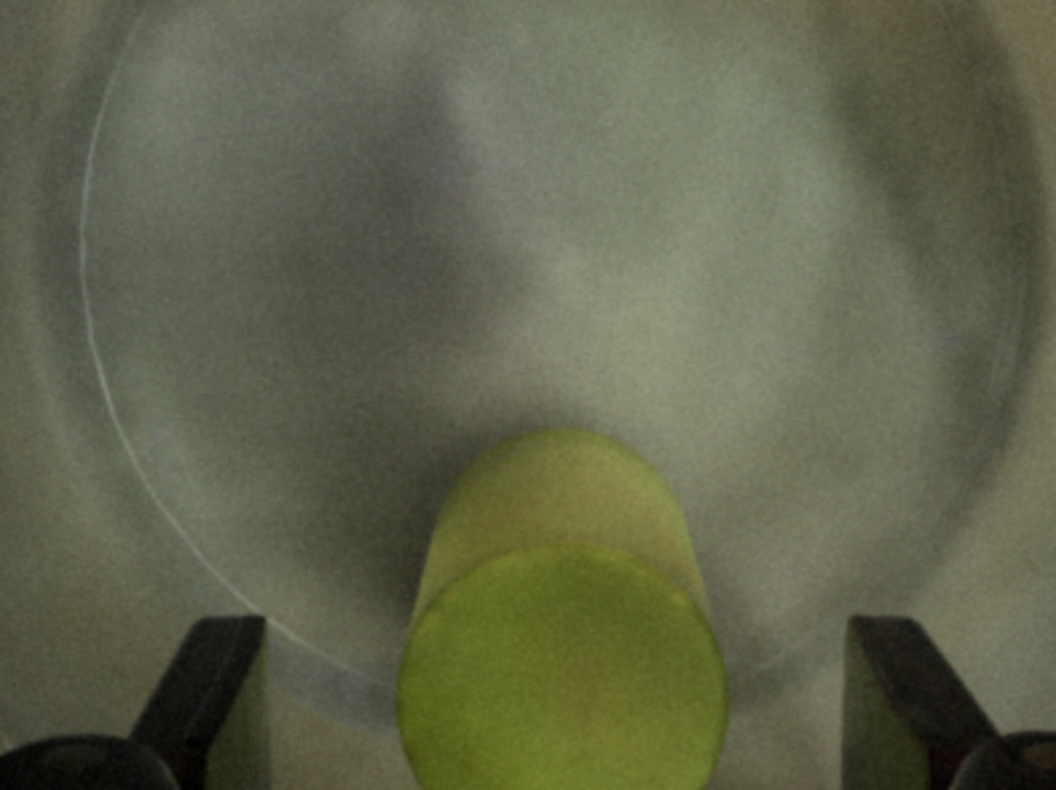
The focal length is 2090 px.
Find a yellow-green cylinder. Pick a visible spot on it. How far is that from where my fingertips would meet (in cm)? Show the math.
Where the fingertips would meet: at (555, 720), depth ≈ 18.1 cm
Yellow-green cylinder: at (553, 732), depth ≈ 18.7 cm
Ahead = object depth − fingertip depth = 18.7 − 18.1 = 0.6 cm
Right of the fingertips ≈ 0.0 cm
Down from the fingertips ≈ 0.2 cm
Straight-line distance = √(ahead² + right² + down²) = √(0.6² + 0.0² + 0.2²) = 0.6 cm
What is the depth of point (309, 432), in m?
0.242
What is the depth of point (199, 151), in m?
0.236
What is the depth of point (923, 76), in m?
0.235
